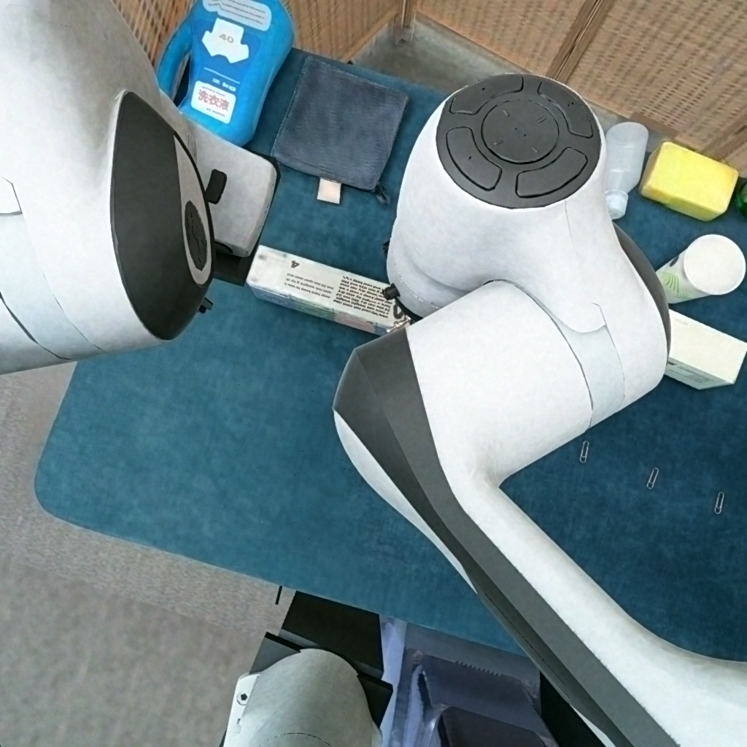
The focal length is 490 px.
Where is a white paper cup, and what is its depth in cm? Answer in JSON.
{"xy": [702, 263], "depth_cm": 64.5}
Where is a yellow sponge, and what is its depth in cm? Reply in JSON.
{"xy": [680, 168], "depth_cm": 65.8}
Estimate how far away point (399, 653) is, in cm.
88.8
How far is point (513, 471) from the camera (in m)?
0.249
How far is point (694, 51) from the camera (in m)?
1.184
